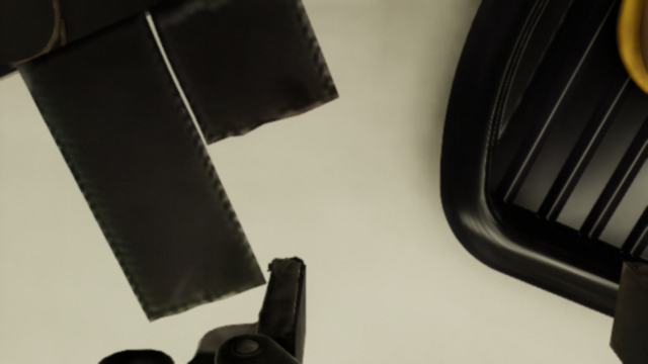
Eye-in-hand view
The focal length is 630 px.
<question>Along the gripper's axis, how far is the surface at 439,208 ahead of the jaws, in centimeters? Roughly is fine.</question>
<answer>6 centimeters</answer>
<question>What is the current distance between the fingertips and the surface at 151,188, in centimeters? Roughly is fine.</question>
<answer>12 centimeters</answer>
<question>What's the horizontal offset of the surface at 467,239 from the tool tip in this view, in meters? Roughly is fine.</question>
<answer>right by 0.01 meters</answer>
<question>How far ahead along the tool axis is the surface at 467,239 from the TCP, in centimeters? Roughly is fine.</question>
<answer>3 centimeters</answer>
